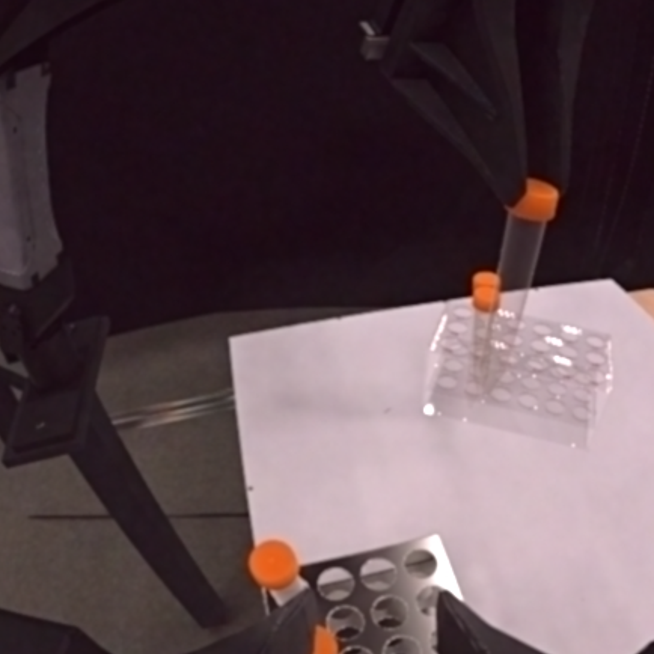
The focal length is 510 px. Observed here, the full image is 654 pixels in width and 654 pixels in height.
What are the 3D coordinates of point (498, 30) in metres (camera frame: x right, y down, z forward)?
(0.057, -0.109, 0.155)

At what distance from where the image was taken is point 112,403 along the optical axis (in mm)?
1501

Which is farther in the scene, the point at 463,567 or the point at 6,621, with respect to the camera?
the point at 463,567

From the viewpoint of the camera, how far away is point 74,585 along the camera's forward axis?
0.982 metres

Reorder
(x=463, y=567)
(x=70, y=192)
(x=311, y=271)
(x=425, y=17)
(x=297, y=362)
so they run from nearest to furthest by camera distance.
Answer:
(x=425, y=17) < (x=463, y=567) < (x=297, y=362) < (x=70, y=192) < (x=311, y=271)

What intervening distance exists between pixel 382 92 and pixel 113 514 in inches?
40.05

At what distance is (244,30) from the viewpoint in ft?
3.283

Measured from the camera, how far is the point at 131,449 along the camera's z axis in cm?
133.0

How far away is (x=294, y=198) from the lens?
128.2cm

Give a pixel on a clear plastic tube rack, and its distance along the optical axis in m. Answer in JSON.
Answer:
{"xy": [513, 398], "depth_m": 0.401}

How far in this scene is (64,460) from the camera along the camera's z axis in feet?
4.310

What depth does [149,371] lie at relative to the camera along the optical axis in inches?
63.53

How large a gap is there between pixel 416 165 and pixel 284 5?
0.506 meters

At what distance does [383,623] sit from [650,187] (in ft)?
5.372

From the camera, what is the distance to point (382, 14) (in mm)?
192

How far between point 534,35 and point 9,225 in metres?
0.408

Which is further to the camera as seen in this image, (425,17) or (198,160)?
(198,160)

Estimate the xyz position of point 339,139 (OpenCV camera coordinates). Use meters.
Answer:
(0.024, -0.458, 1.179)
